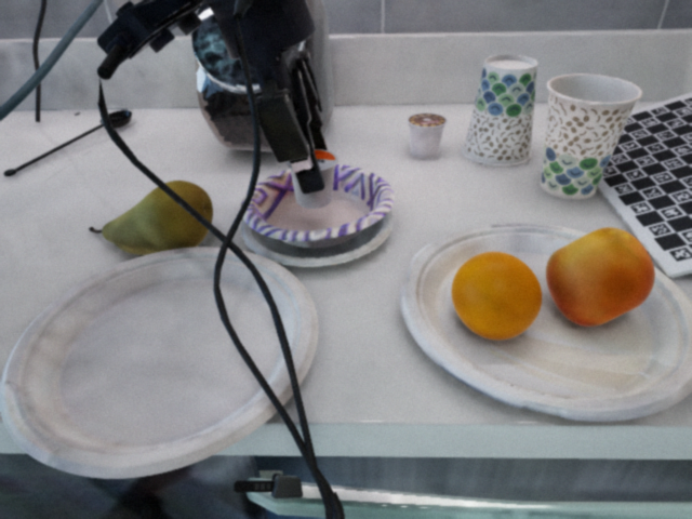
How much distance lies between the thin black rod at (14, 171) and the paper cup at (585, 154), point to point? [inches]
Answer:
26.3
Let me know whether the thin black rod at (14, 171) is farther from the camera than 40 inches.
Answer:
no
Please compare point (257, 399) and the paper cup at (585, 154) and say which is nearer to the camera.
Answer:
point (257, 399)
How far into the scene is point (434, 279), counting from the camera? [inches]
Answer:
17.2
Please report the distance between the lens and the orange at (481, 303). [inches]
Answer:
14.3
